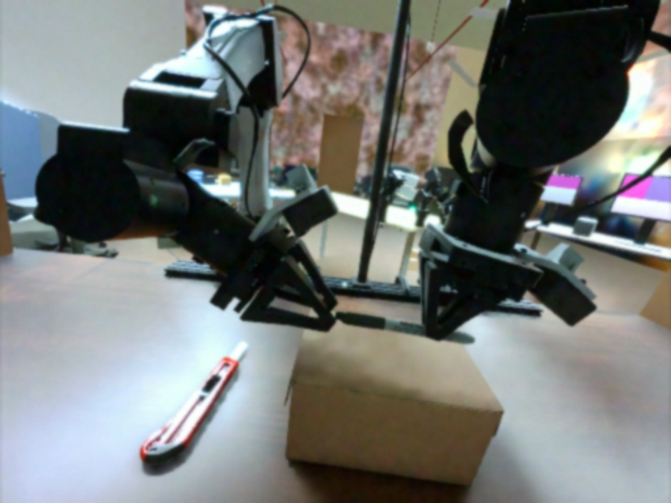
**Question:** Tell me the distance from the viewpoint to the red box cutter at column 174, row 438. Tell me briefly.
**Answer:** Depth: 275 millimetres.

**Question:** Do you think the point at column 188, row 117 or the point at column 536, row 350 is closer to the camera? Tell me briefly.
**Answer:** The point at column 188, row 117 sits closer.

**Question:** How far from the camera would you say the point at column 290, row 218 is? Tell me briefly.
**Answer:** It's roughly 218 millimetres from the lens.

